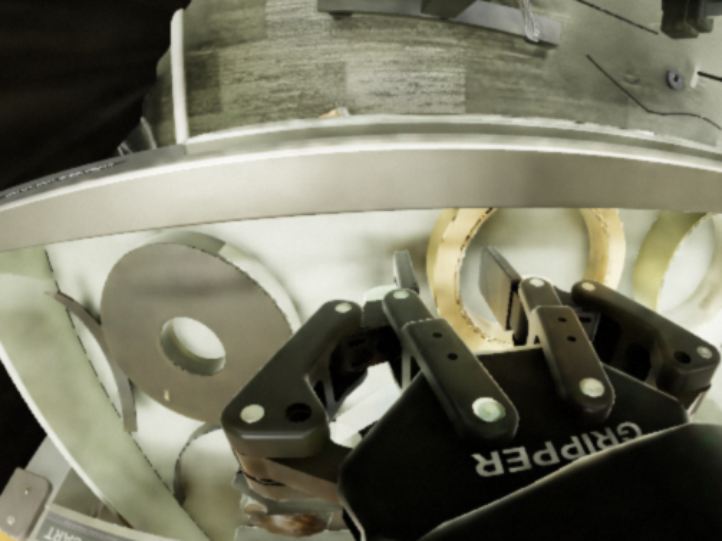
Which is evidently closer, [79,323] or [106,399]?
[79,323]

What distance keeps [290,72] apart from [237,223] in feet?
2.727

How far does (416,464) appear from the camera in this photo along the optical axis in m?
0.062

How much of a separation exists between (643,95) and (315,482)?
4.215ft

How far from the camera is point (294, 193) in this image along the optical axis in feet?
0.271

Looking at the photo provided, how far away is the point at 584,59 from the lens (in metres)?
0.791

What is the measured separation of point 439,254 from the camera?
15.2 centimetres

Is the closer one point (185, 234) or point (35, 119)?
point (185, 234)

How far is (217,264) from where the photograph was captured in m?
0.156

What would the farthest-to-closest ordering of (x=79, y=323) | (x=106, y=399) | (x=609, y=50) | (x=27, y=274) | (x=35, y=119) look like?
(x=609, y=50), (x=35, y=119), (x=106, y=399), (x=79, y=323), (x=27, y=274)

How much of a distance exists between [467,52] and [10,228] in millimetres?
982

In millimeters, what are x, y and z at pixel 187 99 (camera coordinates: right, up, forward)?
(-470, 457, 855)

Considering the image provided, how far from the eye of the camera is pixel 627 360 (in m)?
0.099

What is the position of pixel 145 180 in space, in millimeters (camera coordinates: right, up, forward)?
(-54, 22, 80)

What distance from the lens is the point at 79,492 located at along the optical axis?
0.644 ft

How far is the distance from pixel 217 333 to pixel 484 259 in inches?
5.12

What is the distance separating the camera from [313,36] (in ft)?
2.616

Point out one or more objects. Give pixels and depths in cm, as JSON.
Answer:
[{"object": "curved strip", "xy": [128, 402], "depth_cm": 20.3}]
